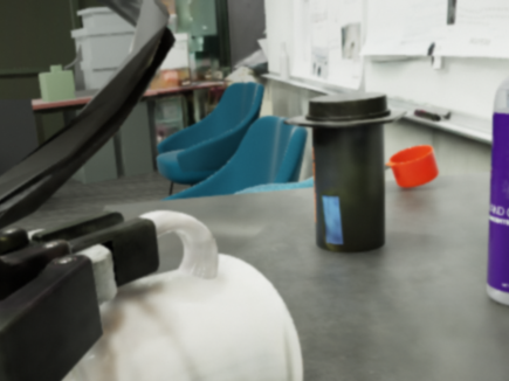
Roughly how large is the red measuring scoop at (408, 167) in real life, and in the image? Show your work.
True size: about 5.1 cm
Opposite edges: (393, 171), (436, 161)
Size in pixels = sqrt((436 - 393)^2 + (171 - 161)^2) = 44 px
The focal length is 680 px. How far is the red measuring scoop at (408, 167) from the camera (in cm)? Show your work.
Distance = focal length * true size / size in pixels = 680 * 5.1 / 44 = 78.8 cm
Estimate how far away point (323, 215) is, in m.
0.613
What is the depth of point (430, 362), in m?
0.398
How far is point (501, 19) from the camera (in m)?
1.271
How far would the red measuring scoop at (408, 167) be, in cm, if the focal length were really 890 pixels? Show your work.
Distance = focal length * true size / size in pixels = 890 * 5.1 / 44 = 103.2 cm
